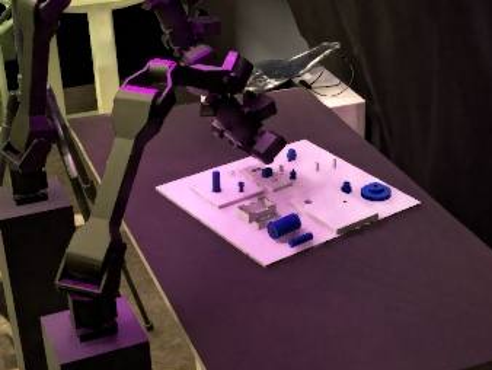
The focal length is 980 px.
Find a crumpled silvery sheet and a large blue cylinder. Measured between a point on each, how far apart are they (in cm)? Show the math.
Crumpled silvery sheet: at (300, 64), depth ~ 303.0 cm
Large blue cylinder: at (281, 226), depth ~ 182.4 cm
Gap in the image plane ~ 48.0 cm
Depth gap = 303.0 - 182.4 = 120.6 cm
Total distance = sqrt(gap in the image plane**2 + depth gap**2) = sqrt(48.0**2 + 120.6**2) = 129.8 cm
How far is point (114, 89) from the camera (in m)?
3.291
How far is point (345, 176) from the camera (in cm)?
207.1
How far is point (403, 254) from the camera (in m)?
1.813
